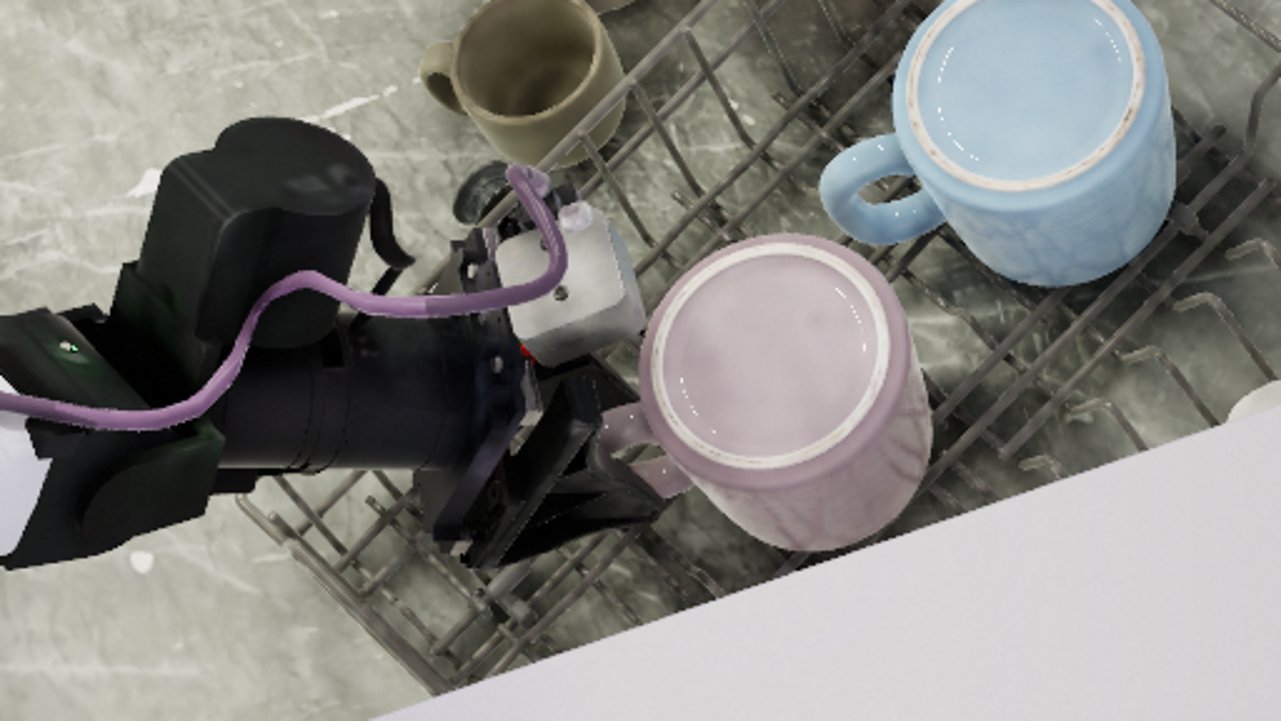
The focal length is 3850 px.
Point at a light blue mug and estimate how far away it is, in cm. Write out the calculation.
Location: (1002, 108)
Endpoints: (863, 142), (1175, 142)
Apparent size = 1175 - 863 = 312 px
Actual size ~ 11.7 cm
Distance from the camera = focal length * actual size / apparent size = 3850 * 11.7 / 312 = 144.4 cm
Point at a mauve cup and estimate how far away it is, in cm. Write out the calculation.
Location: (831, 456)
Endpoints: (651, 320), (927, 459)
Apparent size = sqrt((927 - 651)**2 + (459 - 320)**2) = 309 px
Actual size ~ 11.9 cm
Distance from the camera = focal length * actual size / apparent size = 3850 * 11.9 / 309 = 148.3 cm
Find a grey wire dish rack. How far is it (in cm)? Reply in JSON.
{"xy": [1212, 241], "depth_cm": 148.9}
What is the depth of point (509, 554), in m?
1.43
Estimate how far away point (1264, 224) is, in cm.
149.9
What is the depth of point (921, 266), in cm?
153.2
